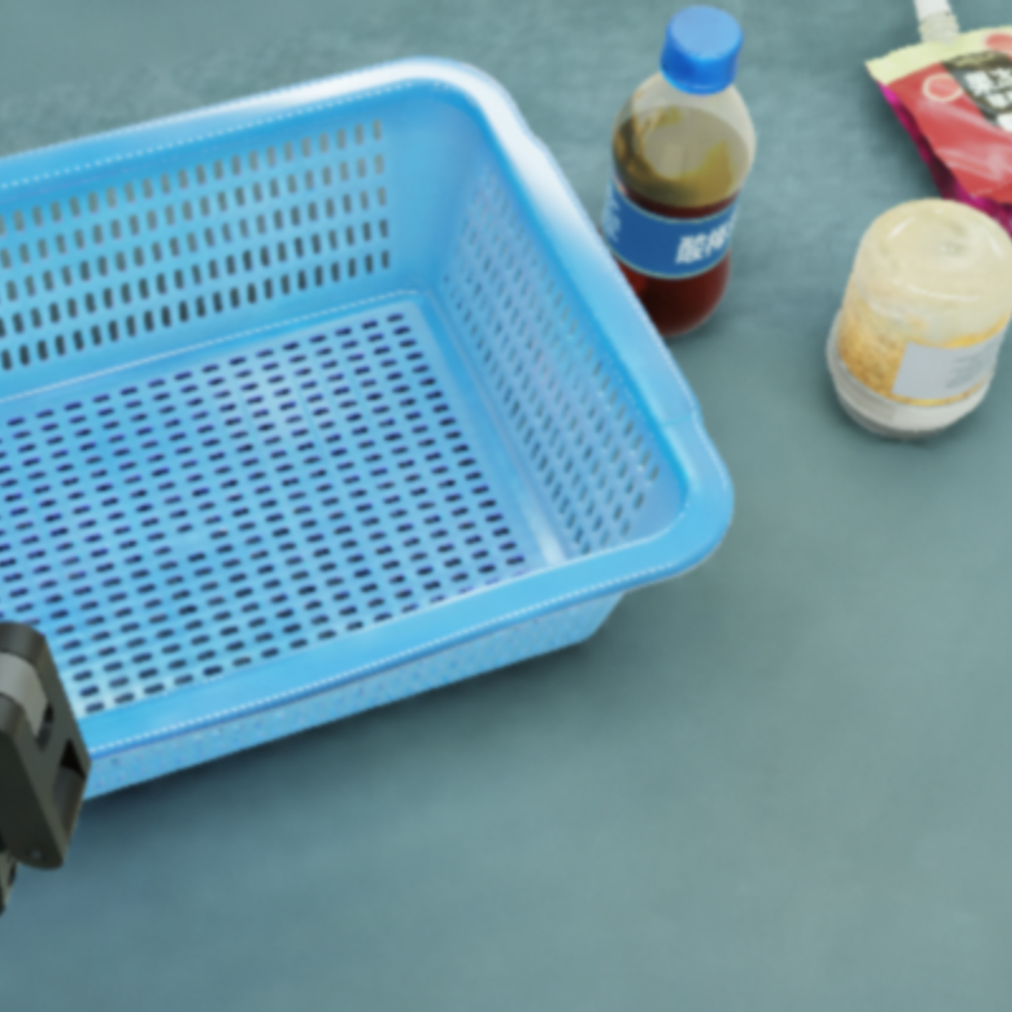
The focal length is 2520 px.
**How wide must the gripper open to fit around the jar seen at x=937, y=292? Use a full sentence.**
The span of the jar seen at x=937, y=292 from edge to edge is 2.6 inches.

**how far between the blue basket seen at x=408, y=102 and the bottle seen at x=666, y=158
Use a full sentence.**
The Euclidean distance from the blue basket seen at x=408, y=102 to the bottle seen at x=666, y=158 measures 4.3 inches.

